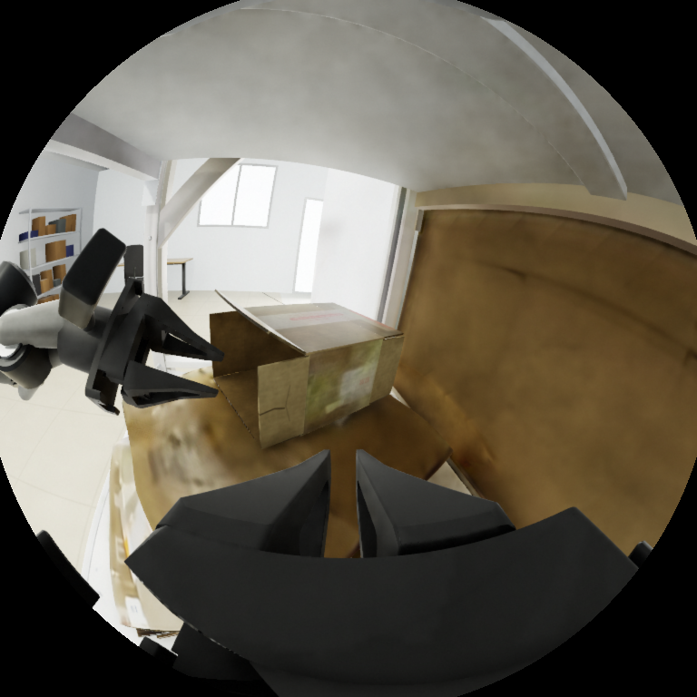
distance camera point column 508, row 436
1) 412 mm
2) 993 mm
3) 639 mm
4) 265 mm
4) 265 mm

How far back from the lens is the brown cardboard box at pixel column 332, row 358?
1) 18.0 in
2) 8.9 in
2) 8.9 in

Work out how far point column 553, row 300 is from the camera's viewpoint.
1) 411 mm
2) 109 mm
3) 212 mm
3) 212 mm

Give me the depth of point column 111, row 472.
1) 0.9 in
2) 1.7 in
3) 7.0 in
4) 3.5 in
3) 7.0 in

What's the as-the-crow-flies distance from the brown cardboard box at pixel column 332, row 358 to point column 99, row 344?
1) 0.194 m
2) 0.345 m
1) 0.194 m

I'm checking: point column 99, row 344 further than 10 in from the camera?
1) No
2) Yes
1) No

